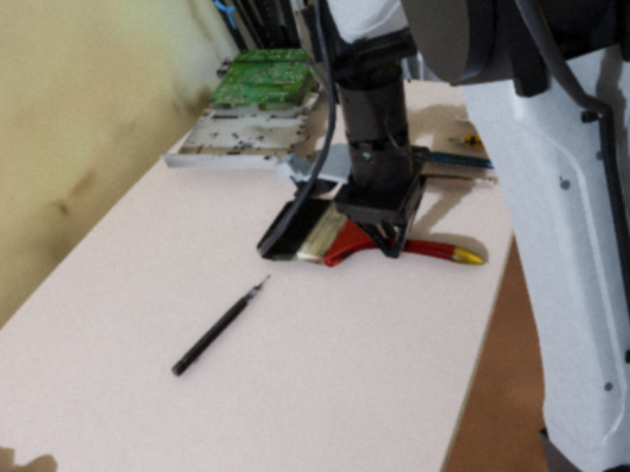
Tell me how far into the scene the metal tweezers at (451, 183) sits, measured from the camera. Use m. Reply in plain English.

The depth of the metal tweezers at (451, 183) is 0.710 m.

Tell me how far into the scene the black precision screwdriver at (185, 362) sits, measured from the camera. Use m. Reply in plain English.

The depth of the black precision screwdriver at (185, 362) is 0.585 m.

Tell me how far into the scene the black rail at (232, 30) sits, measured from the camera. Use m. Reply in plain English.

The depth of the black rail at (232, 30) is 0.958 m.

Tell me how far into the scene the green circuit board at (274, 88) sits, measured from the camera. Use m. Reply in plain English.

The depth of the green circuit board at (274, 88) is 0.850 m.

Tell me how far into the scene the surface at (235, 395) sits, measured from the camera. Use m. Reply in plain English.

The depth of the surface at (235, 395) is 0.558 m.

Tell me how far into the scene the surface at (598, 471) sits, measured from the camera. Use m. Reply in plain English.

The depth of the surface at (598, 471) is 0.277 m.

